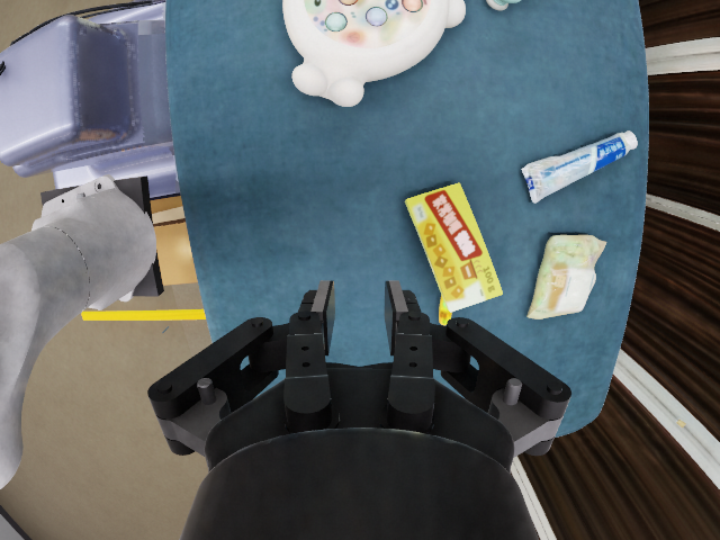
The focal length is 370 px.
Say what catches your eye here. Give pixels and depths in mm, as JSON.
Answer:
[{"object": "beige snack bag", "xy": [560, 263], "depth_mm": 466}]

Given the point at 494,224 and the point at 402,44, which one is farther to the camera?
the point at 494,224

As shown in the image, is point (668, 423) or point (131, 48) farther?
point (668, 423)

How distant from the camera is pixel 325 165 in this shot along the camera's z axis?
0.45 metres

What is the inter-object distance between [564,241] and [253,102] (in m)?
0.45

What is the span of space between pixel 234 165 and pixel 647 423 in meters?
1.06

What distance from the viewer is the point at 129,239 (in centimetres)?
40.5

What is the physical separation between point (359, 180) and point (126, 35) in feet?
1.71

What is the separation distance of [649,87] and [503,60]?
62.3cm

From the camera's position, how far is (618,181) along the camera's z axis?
18.23 inches

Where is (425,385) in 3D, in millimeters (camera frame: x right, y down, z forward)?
(17, 31, 94)

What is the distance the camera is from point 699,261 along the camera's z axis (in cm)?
74.0

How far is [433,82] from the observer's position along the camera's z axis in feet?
1.37

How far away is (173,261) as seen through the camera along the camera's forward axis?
812 millimetres

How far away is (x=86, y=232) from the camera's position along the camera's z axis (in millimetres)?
335

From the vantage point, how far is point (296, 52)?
1.304 feet

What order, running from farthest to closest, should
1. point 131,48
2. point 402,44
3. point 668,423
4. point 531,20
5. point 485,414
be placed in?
point 668,423 → point 131,48 → point 531,20 → point 402,44 → point 485,414

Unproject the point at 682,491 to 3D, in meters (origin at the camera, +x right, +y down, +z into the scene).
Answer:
(0.723, 0.496, 0.500)
